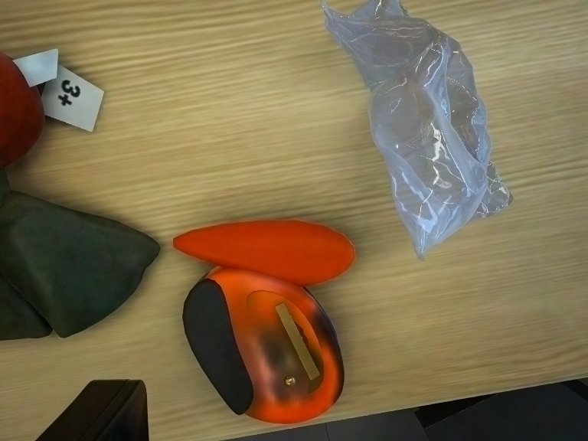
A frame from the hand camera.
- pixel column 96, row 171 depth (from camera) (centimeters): 29.9
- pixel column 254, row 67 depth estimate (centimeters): 29.7
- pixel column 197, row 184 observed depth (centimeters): 30.2
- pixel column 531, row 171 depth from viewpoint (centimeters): 30.8
